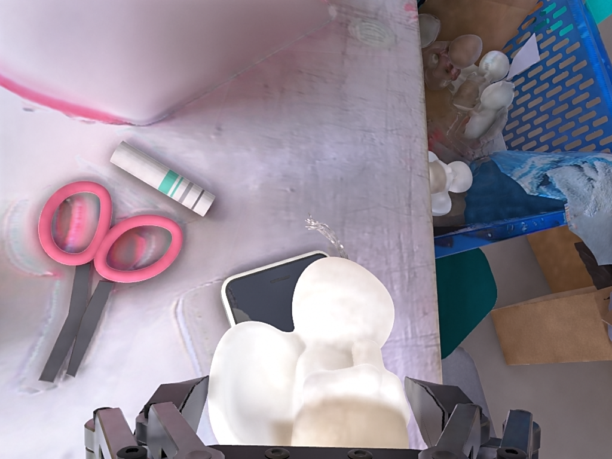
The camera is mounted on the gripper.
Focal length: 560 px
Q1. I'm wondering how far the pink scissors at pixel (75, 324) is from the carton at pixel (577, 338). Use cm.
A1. about 108.7 cm

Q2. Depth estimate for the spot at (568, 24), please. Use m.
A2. about 0.801 m

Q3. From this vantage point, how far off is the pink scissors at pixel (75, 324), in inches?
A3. about 12.3 in

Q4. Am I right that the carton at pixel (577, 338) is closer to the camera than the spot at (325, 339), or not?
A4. no

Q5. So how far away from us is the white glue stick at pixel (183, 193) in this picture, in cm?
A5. about 34.6 cm

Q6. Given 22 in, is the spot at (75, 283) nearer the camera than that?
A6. yes

